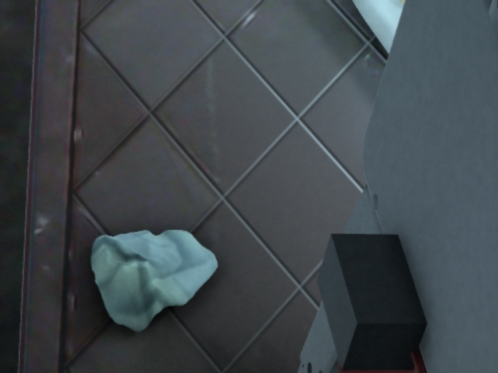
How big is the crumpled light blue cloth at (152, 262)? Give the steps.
Physical size ≈ 6.2 cm
Opposite edges: (101, 295), (194, 237)
Apparent size = √((194 - 101)² + (295 - 237)²) = 110 px
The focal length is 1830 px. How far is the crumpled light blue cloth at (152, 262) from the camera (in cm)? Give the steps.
Depth = focal length · physical size / apparent size = 1830 · 6.2 / 110 = 103.1 cm
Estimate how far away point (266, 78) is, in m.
1.048
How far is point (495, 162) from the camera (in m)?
0.519
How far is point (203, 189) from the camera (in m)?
1.015
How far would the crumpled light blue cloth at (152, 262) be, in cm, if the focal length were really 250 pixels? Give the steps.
Depth = focal length · physical size / apparent size = 250 · 6.2 / 110 = 14.1 cm
